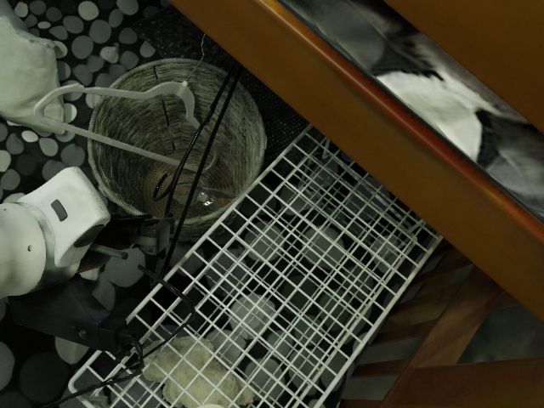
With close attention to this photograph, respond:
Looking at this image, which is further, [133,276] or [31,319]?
[133,276]

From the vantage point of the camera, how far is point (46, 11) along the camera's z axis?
1164 millimetres

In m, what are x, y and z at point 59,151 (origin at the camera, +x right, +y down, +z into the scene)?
(-0.424, -0.104, 1.115)

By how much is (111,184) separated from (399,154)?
56.5 cm

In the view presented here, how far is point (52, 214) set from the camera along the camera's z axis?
0.523 metres

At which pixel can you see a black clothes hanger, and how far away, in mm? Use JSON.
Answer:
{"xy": [160, 263], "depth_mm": 747}

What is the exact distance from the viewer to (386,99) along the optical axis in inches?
16.58

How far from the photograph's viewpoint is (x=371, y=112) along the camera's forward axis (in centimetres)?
43.3

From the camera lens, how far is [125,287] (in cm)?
104.6

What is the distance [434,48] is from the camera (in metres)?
0.362

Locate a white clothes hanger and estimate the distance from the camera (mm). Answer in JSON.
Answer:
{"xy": [37, 109], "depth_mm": 748}

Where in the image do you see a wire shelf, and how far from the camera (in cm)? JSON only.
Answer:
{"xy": [388, 308], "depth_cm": 74.1}

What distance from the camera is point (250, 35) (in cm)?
46.7

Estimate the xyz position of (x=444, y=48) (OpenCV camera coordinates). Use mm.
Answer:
(104, -94, 337)

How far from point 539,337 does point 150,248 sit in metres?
1.841

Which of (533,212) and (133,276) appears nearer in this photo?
(533,212)

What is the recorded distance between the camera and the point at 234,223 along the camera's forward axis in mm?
1120

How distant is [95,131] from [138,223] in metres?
0.279

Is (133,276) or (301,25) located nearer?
(301,25)

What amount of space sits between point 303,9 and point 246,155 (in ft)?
1.956
